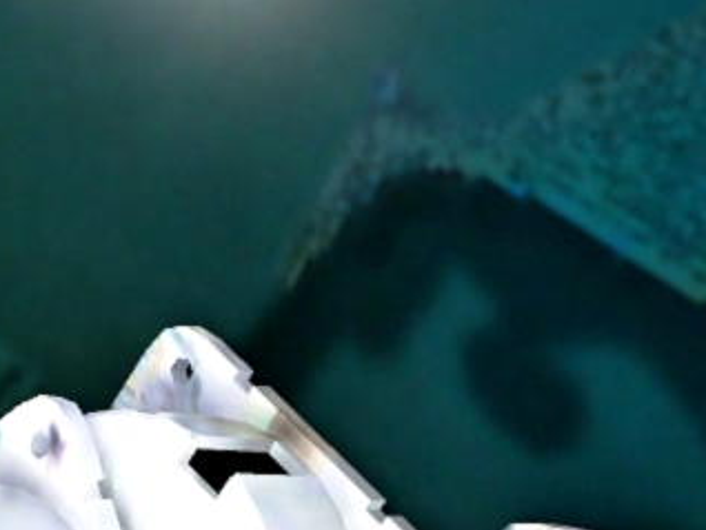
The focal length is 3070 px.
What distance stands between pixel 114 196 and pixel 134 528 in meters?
0.045

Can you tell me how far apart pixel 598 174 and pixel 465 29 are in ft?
0.074

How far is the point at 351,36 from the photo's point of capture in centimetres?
32.9

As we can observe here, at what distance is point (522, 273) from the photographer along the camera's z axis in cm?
31.5

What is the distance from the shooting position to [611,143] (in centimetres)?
31.0

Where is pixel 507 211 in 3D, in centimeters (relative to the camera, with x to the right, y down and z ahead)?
(1.6, -0.5, 31.7)

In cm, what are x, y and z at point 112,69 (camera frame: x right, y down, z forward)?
(-2.7, -2.2, 34.7)

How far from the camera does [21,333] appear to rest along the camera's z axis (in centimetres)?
35.3

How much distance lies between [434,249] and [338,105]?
0.066ft

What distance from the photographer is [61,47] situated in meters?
0.351

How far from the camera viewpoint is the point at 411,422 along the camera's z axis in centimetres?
32.2

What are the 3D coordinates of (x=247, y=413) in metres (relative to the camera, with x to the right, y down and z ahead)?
(-0.011, 0.016, 0.330)

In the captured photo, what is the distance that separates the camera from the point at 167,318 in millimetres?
341

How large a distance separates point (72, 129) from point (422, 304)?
5.2cm

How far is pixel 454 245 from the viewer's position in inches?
12.60

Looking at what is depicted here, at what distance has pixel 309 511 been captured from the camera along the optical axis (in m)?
0.318

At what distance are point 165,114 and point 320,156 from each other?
2.2 centimetres
